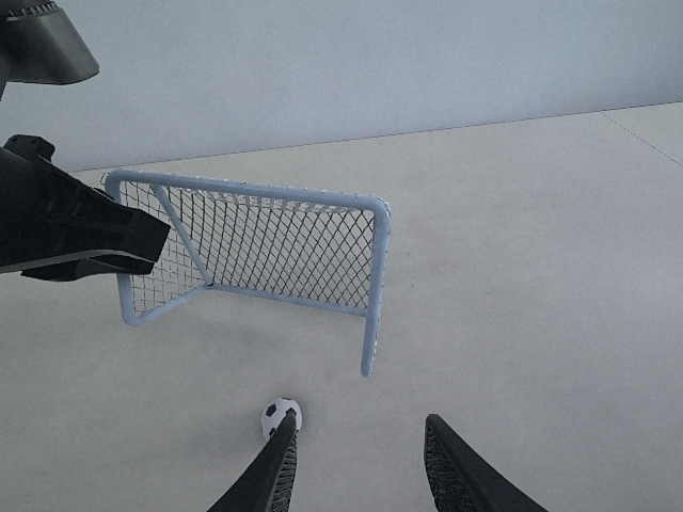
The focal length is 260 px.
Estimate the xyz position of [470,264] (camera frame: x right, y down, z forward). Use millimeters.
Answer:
(166, 10, 337)

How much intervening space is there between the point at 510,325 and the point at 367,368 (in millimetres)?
206

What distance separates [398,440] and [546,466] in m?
0.122

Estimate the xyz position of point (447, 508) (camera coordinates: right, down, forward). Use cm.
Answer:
(3.4, 8.1, 8.4)

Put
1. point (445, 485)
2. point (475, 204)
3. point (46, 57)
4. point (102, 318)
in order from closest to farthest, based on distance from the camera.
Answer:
point (445, 485)
point (46, 57)
point (102, 318)
point (475, 204)

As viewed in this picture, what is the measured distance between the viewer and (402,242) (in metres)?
0.360

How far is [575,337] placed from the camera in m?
0.279

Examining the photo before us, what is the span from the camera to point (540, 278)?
0.322m

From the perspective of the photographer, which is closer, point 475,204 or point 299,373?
point 299,373

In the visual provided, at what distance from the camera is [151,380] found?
264 mm

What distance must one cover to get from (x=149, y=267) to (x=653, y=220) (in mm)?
625

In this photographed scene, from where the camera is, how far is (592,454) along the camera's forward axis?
22.1cm

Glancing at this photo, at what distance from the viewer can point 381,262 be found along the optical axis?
0.503 feet

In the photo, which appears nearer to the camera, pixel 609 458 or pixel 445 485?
pixel 445 485

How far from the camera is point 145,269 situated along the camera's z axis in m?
0.202

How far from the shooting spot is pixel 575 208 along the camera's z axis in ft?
1.283

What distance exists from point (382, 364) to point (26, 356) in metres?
0.382

